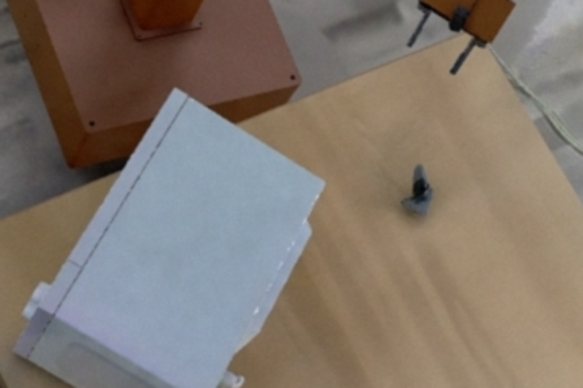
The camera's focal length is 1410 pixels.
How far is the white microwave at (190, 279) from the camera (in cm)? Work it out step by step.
Actual span: about 33.5 cm
Edge pixels: (92, 218), (262, 325)
Span in the image = sqrt((262 - 92)^2 + (325 - 218)^2) = 201 px
Depth = focal length * actual span / span in the image = 1410 * 33.5 / 201 = 235.0 cm
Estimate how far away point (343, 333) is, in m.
2.624
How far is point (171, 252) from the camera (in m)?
2.273
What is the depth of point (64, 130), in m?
3.293
